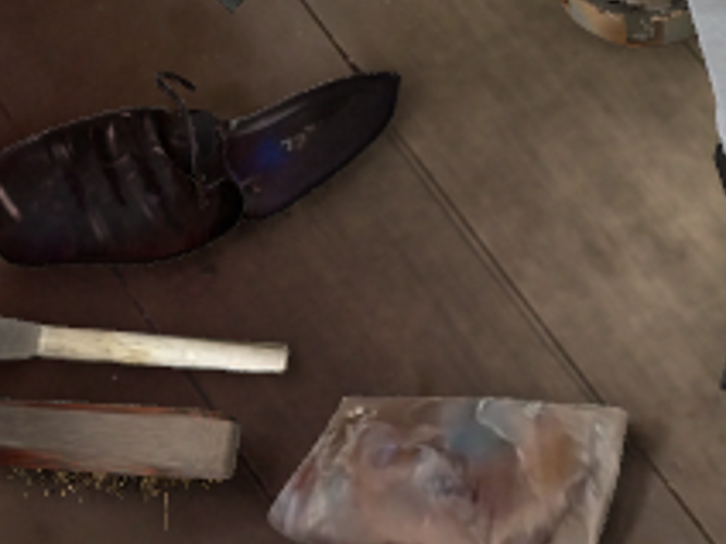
> Tell me if the flat scraper seen at (18,337) is nearer to the camera than 6 m. Format: JSON
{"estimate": true}
> Checking: how far is the black shoe seen at (244,165) from my camera right now, in m? Format: JSON
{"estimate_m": 2.51}
> Is the spot at pixel (323,121) more distant from the camera than 2 m? Format: JSON
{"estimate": true}
> What depth does the camera see the crumpled bag seen at (409,501) at, in m? Format: JSON
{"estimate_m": 2.35}
> What depth would a depth sensor at the camera report for the metal clutch bell seen at (580,8), in m? Format: JSON
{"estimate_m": 2.54}
> In this image, is the spot at pixel (679,94) over 1 m away from the camera? Format: JSON
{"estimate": true}
